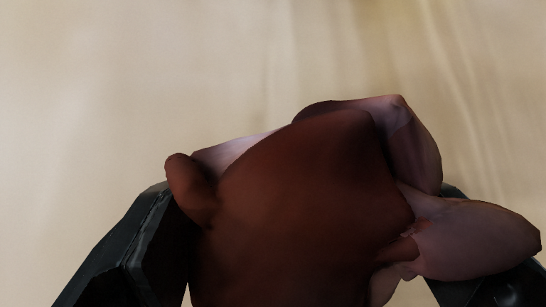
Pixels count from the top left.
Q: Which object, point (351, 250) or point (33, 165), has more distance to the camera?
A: Point (33, 165)
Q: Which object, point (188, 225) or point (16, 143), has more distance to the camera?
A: Point (16, 143)
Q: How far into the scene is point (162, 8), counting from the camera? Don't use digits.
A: One hundred eighty-nine millimetres
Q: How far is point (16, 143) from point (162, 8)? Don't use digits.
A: One hundred thirty-five millimetres
